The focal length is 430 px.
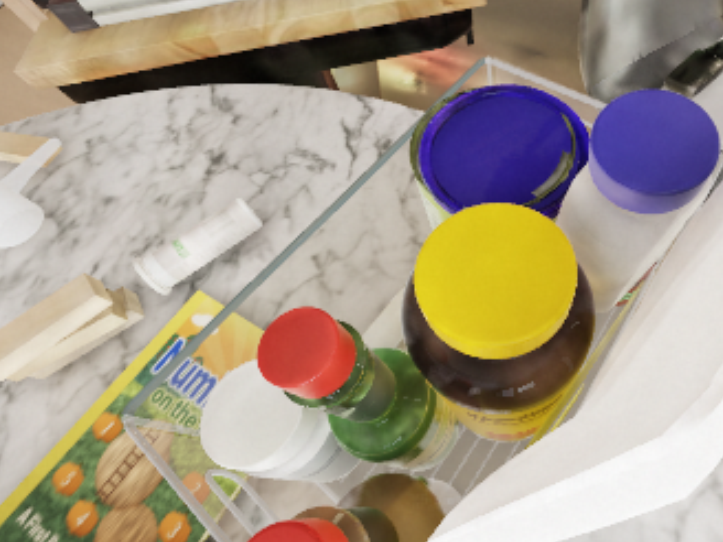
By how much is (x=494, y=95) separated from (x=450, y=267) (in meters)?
0.124

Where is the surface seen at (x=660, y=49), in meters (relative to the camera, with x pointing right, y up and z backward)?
(0.598, 0.444, -0.694)

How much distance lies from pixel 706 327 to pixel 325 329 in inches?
3.82

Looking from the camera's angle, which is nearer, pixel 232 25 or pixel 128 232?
pixel 128 232

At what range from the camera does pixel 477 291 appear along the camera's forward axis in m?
0.137

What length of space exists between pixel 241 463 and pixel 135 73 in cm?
64.3

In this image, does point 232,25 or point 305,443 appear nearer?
point 305,443

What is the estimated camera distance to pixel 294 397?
0.142m

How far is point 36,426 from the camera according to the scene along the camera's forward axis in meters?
0.383

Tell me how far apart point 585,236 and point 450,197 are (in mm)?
71

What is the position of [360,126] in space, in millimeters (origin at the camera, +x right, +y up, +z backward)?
(12, 142, -424)

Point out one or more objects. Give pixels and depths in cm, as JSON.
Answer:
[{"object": "white package", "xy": [693, 415], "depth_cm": 3.9}, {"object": "small white tube", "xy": [214, 232], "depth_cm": 37.9}]

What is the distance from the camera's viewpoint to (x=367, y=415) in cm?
16.7

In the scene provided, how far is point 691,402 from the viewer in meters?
0.040

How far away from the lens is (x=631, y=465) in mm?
43

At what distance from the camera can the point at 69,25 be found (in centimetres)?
69.2

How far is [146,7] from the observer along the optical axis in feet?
2.173
